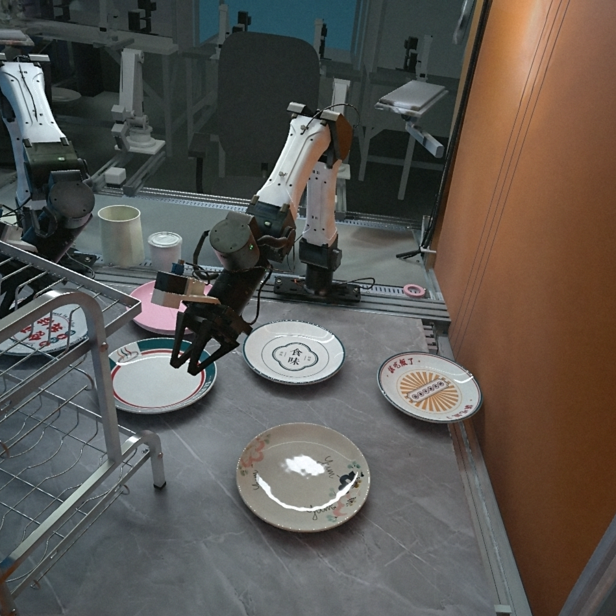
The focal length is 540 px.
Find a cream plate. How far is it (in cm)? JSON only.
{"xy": [273, 484], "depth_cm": 78.5}
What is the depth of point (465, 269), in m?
1.19
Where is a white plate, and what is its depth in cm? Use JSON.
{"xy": [297, 347], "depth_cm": 107.3}
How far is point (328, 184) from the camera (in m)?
1.03
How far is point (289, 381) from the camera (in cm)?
96.0
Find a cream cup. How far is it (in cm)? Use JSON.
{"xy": [131, 250], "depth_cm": 124.2}
